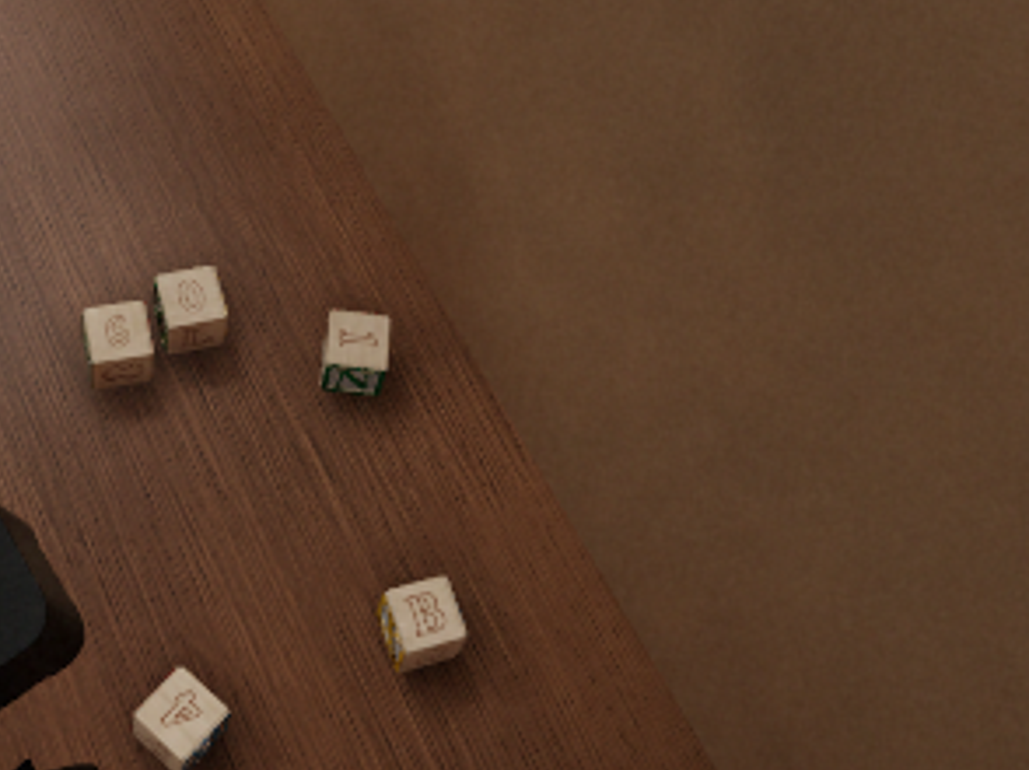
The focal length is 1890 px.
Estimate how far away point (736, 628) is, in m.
0.77
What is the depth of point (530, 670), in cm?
85.8
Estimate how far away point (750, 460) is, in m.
0.71
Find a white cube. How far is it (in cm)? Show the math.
Location: (113, 348)
Edges: (112, 304), (124, 384)
Size in the image = √((124 − 112)² + (384 − 304)²) = 81 px
Real size ≈ 3.9 cm
Depth = focal length × real size / size in the image = 1890 × 3.9 / 81 = 91.0 cm
